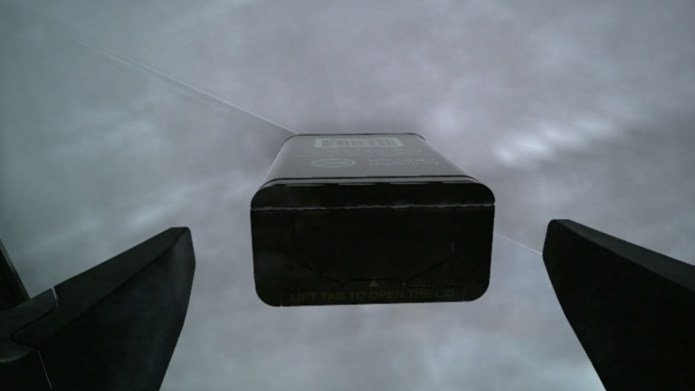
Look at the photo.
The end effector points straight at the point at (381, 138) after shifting 0.010 m to the right and 0.005 m up.
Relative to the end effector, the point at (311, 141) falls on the left.
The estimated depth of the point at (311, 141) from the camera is 0.170 m.
